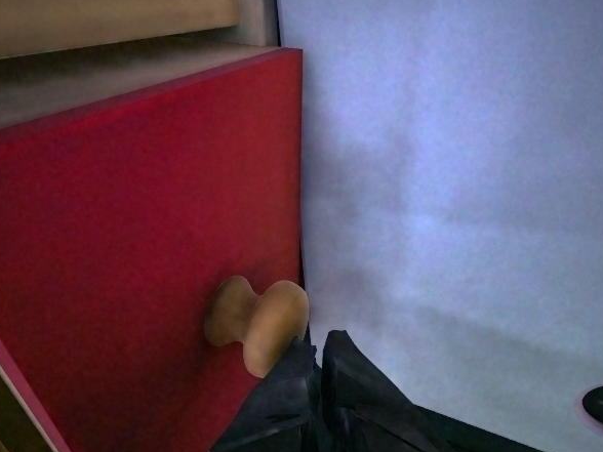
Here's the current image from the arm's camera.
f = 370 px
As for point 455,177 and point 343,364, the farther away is point 455,177.
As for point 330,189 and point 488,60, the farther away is point 330,189.
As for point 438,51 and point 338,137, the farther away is point 338,137.
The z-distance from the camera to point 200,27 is 9.2 centimeters.
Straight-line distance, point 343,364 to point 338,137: 6.7 centimeters.
